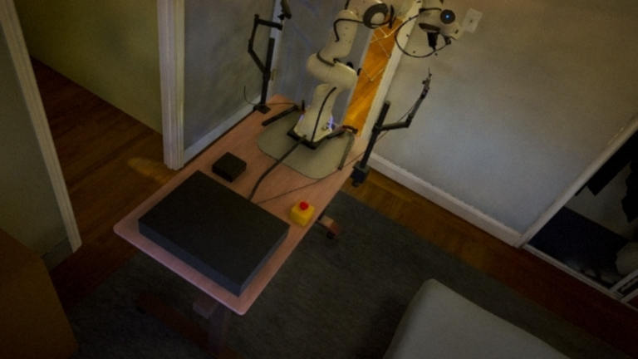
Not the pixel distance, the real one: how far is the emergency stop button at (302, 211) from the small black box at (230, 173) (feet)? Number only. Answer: 1.2
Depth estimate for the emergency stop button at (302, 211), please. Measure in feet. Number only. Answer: 6.4
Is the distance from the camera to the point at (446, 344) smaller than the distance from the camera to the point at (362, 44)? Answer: yes
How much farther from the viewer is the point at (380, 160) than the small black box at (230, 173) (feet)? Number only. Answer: 4.6
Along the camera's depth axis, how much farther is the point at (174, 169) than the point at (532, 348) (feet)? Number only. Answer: 3.2
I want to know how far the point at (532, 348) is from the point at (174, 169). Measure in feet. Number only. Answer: 7.8
